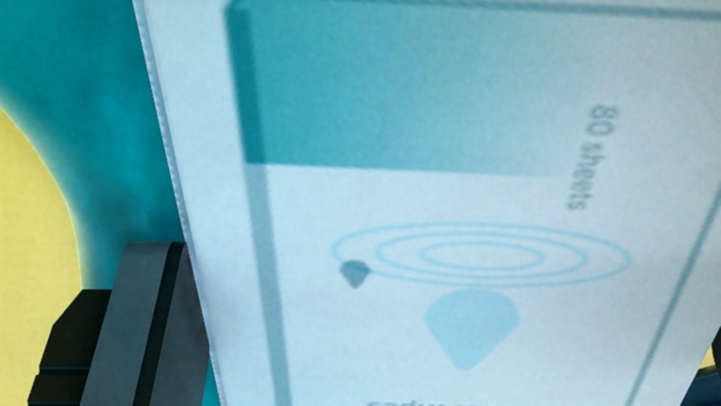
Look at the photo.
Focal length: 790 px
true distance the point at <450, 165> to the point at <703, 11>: 27 millimeters
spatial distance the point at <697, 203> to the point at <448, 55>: 34 millimeters
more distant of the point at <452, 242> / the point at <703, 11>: the point at <452, 242>
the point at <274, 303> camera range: 96 millimeters
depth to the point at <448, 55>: 71 millimeters
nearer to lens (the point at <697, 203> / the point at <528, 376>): the point at <697, 203>
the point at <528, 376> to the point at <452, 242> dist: 29 millimeters
